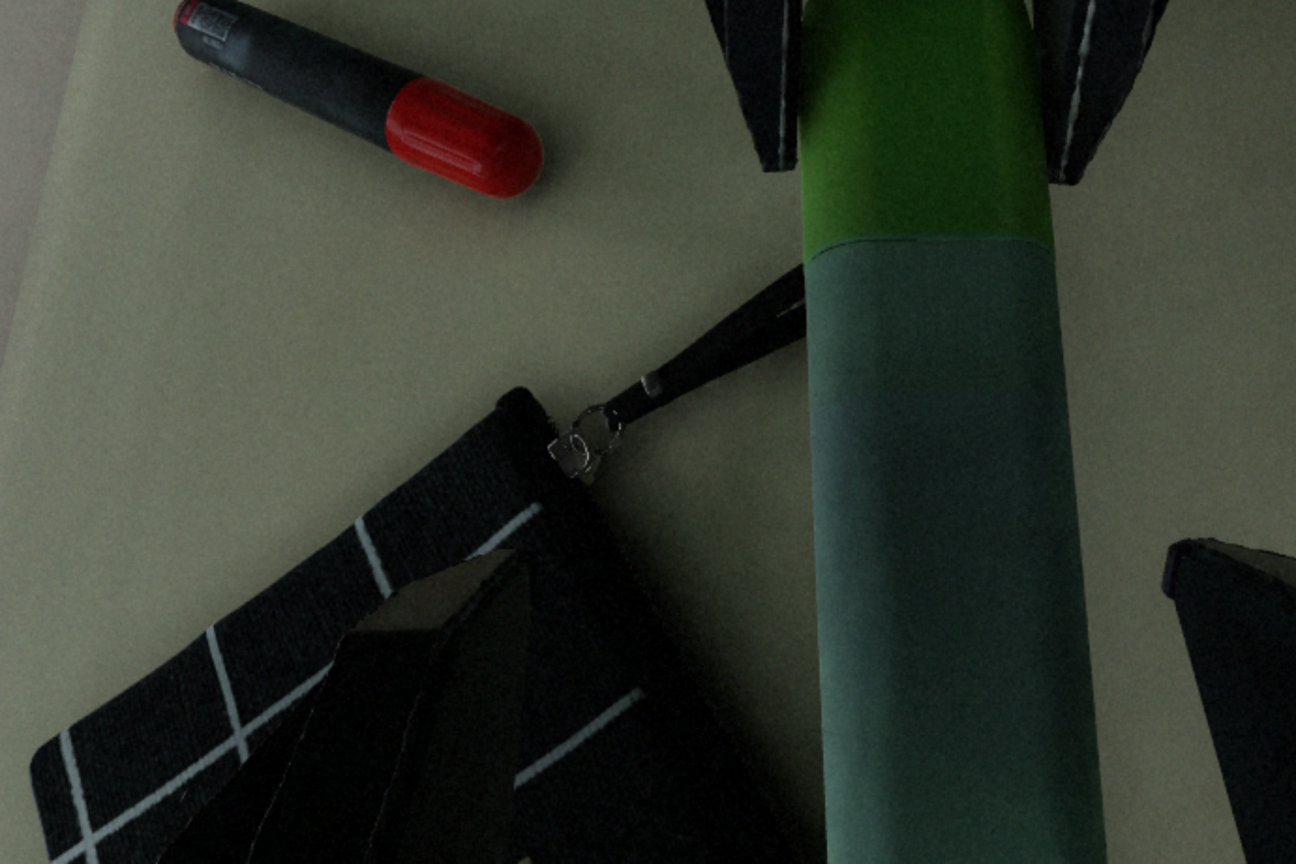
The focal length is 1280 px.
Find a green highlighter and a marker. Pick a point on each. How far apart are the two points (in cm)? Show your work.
Green highlighter: pixel (1008, 773), depth ≈ 11.3 cm
Marker: pixel (353, 75), depth ≈ 28.4 cm
Difference in the image plane ≈ 14.9 cm
Depth difference = 28.4 − 11.3 = 17.1 cm
Distance = √(difference in the image plane² + depth difference²) = √(14.9² + 17.1²) = 22.7 cm
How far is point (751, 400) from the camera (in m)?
0.235
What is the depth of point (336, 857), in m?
0.062
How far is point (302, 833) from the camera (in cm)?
6.4
